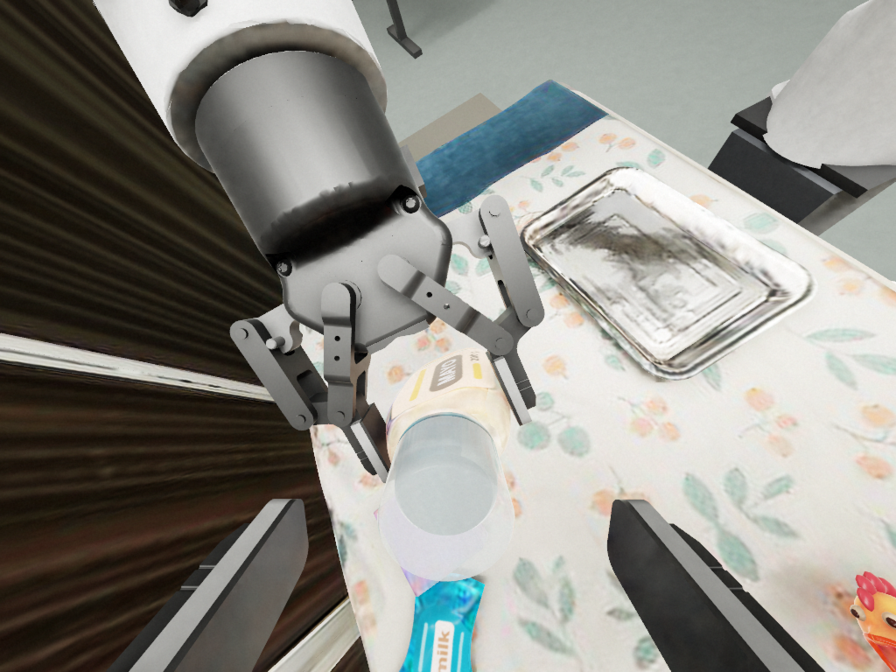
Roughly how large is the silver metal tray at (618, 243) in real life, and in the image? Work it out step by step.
Physical span ≈ 25.8 cm
Edge pixels: (587, 183), (748, 341)
Span in the image = √((748 − 587)² + (341 − 183)²) = 226 px
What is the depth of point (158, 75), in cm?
8.2
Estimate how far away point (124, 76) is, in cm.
42.8
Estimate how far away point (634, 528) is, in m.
0.066
